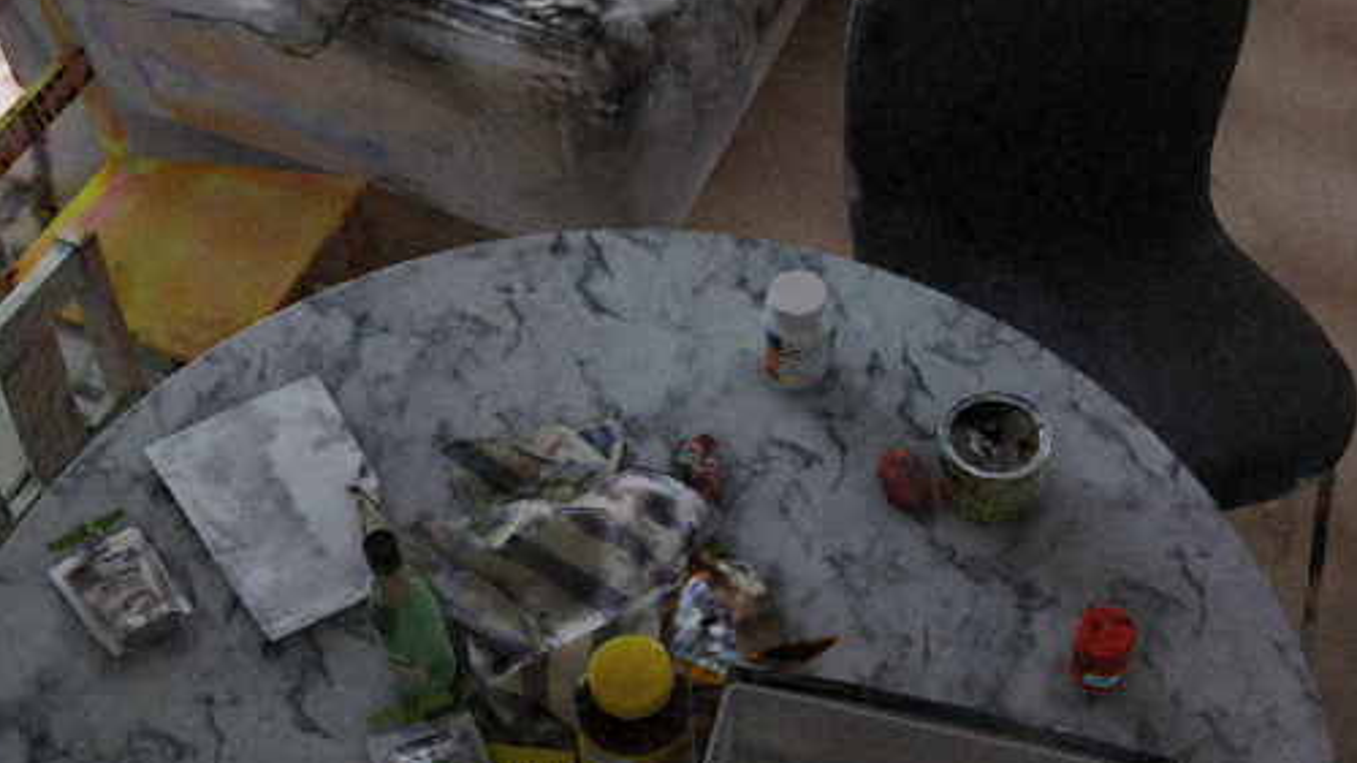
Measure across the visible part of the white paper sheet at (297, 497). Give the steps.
Actual span: about 14.1 cm
Edges: (209, 548), (366, 459)
Span in pixels = sqrt((366 - 209)^2 + (548 - 459)^2) = 180 px
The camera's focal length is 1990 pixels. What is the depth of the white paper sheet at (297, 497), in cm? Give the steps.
Depth = focal length * actual span / span in pixels = 1990 * 14.1 / 180 = 155.9 cm
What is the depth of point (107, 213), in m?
2.458
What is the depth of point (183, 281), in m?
2.393
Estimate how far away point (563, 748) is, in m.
1.459
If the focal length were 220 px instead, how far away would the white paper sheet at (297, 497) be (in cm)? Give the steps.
Depth = focal length * actual span / span in pixels = 220 * 14.1 / 180 = 17.2 cm
